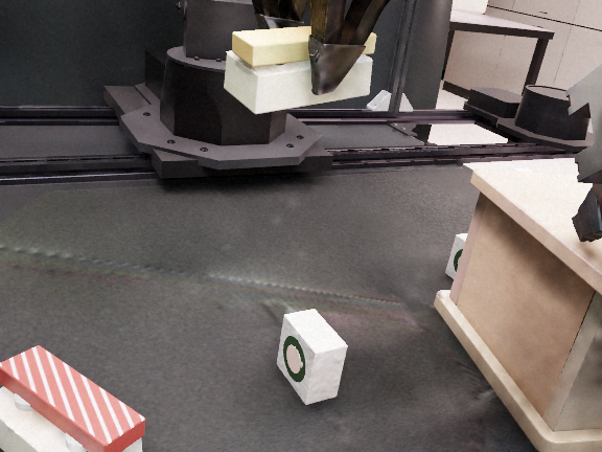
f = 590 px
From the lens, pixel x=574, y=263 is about 29 cm away.
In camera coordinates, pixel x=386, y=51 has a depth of 88 cm.
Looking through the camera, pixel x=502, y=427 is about 33 cm away.
